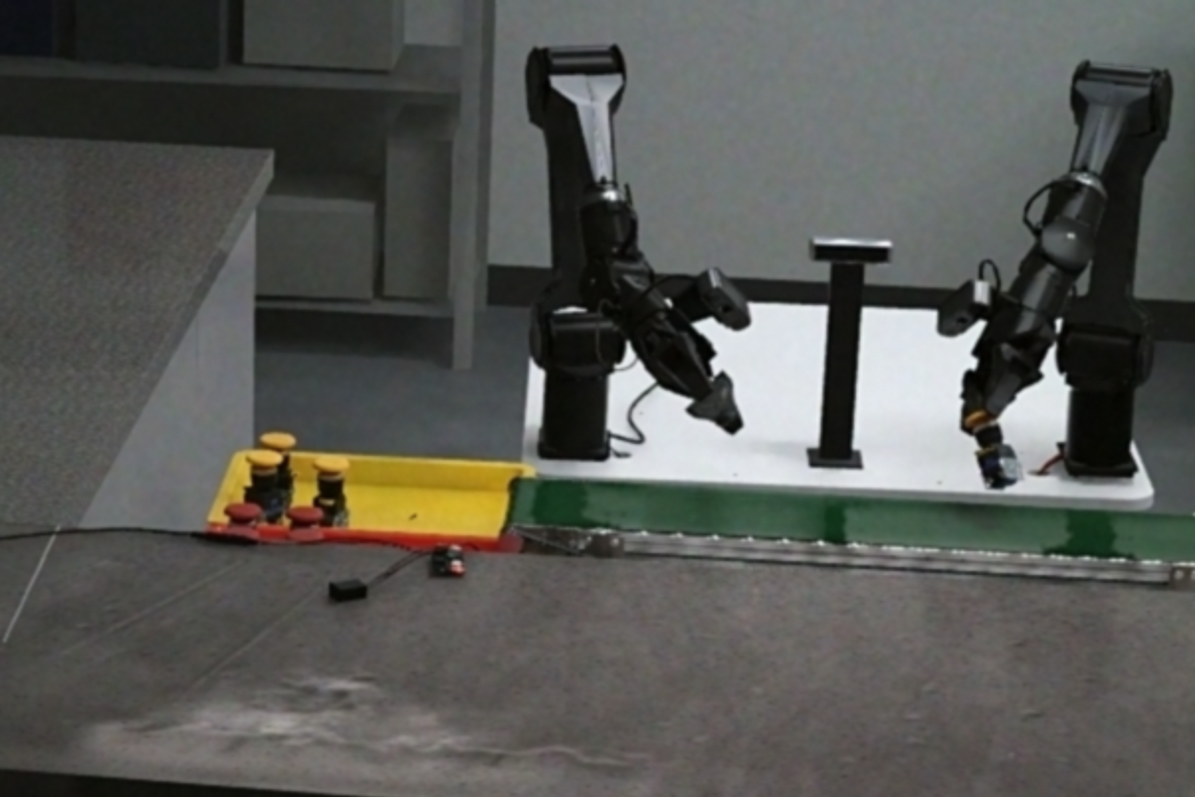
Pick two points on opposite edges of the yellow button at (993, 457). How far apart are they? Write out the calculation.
Actual size ≈ 7.8 cm
Edges: (972, 414), (1007, 485)
Size in pixels = √((1007 - 972)² + (485 - 414)²) = 79 px
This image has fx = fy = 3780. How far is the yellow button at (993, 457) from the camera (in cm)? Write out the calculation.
Distance = focal length × actual size / size in pixels = 3780 × 7.8 / 79 = 373.2 cm
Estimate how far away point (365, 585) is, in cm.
339.0
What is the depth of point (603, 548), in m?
3.67
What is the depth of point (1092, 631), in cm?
338.7
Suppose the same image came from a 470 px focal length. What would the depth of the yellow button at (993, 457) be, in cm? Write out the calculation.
Distance = focal length × actual size / size in pixels = 470 × 7.8 / 79 = 46.4 cm
